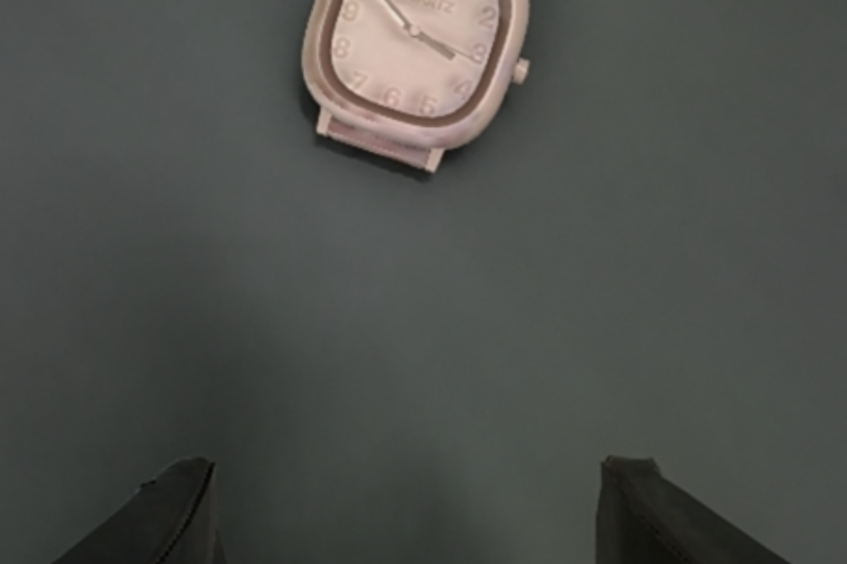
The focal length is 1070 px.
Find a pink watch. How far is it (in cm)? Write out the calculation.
Location: (390, 70)
Edge pixels: (311, 12), (528, 20)
Size in the image = √((528 - 311)² + (20 - 12)²) = 217 px
Physical size ≈ 3.5 cm
Depth = focal length · physical size / size in the image = 1070 · 3.5 / 217 = 17.3 cm
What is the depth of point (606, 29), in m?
0.188
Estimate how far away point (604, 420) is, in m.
0.176
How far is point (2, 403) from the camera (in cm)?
17.5
